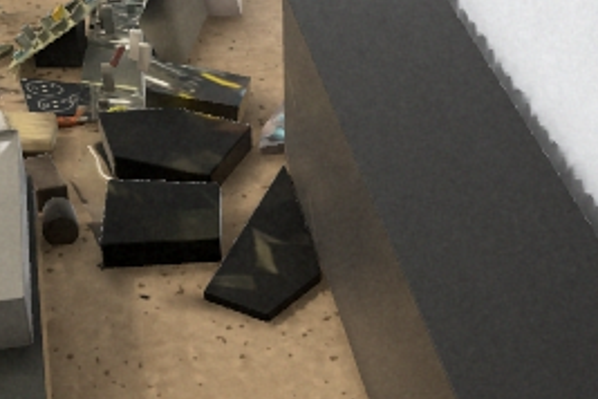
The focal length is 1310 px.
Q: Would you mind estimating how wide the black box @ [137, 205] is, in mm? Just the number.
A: 86
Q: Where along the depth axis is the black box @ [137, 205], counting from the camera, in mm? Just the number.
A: 976
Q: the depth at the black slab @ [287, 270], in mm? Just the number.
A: 938
